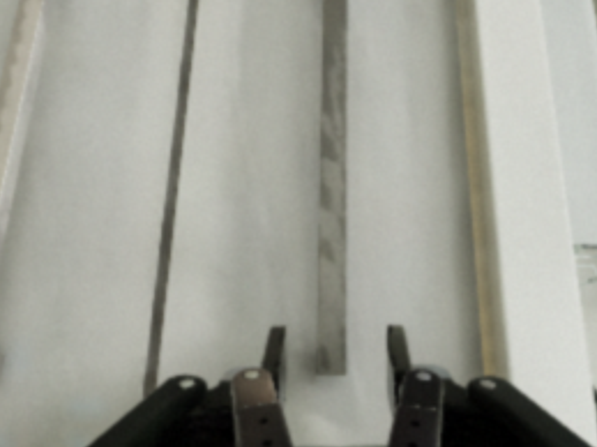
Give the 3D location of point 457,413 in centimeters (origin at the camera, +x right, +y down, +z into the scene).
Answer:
(4.7, 5.5, 15.4)

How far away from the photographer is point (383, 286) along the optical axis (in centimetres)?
26.3

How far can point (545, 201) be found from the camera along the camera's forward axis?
24.8cm

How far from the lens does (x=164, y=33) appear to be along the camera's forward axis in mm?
309

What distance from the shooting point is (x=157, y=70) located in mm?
302

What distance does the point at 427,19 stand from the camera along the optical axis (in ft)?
1.00

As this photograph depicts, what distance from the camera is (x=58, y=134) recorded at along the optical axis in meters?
0.29

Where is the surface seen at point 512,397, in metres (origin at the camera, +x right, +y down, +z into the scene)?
(0.061, 0.049, 0.148)

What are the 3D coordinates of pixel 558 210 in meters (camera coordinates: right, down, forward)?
(0.127, -0.007, 0.246)

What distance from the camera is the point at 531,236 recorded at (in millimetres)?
244

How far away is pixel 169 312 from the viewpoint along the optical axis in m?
0.26

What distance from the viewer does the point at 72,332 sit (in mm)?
265
